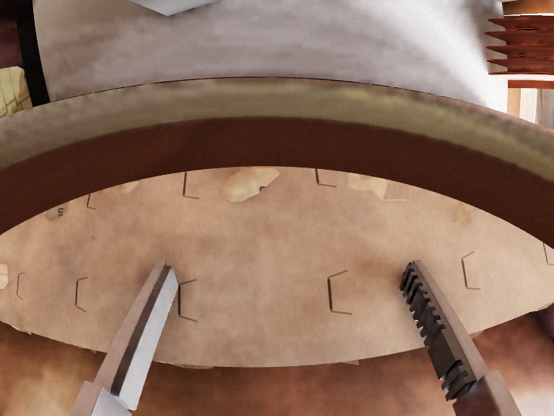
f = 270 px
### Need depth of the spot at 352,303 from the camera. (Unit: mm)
103 mm

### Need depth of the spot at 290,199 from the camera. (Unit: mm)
122 mm

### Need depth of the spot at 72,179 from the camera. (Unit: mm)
16 mm

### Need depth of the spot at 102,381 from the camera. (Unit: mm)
51 mm

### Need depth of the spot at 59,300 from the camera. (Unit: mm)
112 mm

